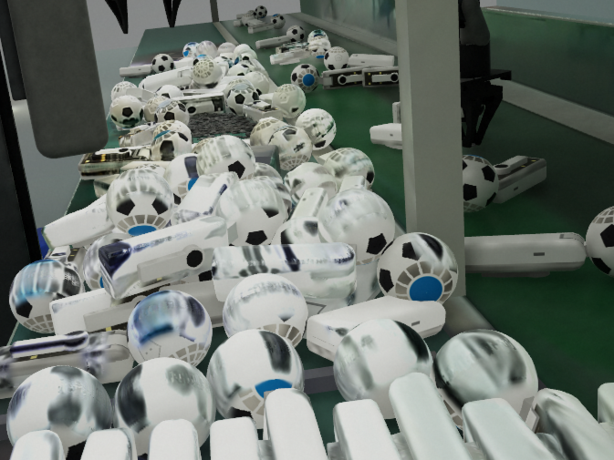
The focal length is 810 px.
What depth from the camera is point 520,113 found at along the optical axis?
1376 millimetres

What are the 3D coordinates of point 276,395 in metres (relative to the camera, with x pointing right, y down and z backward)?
(-0.017, 0.096, -0.465)

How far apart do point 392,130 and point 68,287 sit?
63.7 centimetres

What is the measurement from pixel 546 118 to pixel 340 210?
2.562 ft

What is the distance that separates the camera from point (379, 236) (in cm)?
64.5

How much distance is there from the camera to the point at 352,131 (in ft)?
4.464

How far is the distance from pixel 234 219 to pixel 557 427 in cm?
35.4

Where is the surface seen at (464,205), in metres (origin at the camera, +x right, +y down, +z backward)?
(0.170, -0.027, -0.879)

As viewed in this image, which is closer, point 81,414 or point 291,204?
point 81,414

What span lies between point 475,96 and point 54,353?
0.712m

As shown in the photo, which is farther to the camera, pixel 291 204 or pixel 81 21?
pixel 81 21

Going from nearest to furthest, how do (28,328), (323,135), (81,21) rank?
(28,328) → (81,21) → (323,135)

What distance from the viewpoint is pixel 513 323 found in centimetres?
64.0

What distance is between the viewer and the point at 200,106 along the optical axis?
63.57 inches

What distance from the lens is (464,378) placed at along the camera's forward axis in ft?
1.546

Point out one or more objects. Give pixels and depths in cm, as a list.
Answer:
- soccer ball headed toy [263,215]: 70.3 cm

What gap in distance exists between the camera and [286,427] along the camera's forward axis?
43.8 cm

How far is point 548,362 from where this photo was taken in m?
0.579
